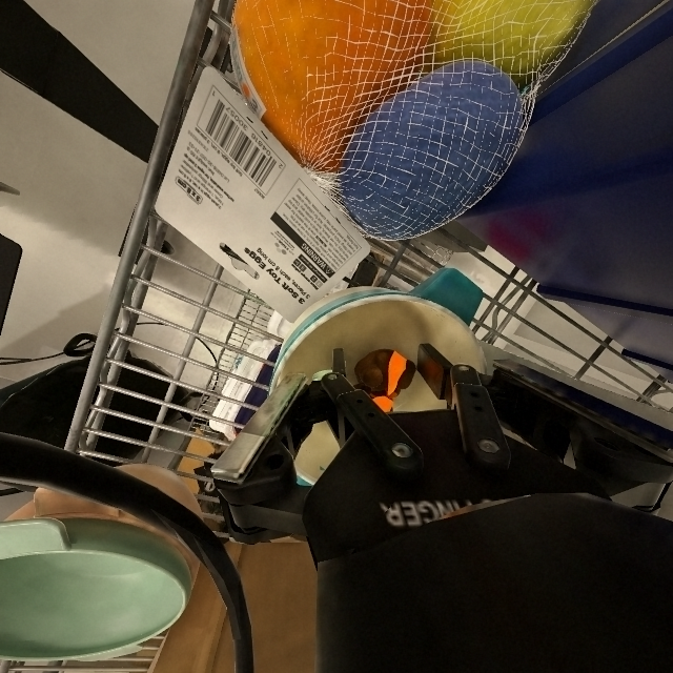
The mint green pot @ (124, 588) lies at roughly 7in from the camera.
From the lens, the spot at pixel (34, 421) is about 23in away.
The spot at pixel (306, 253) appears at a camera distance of 5in.
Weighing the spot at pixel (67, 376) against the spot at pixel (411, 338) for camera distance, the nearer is the spot at pixel (411, 338).
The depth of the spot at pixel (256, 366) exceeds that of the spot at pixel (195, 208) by 18in.
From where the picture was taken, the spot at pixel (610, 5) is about 4in away.
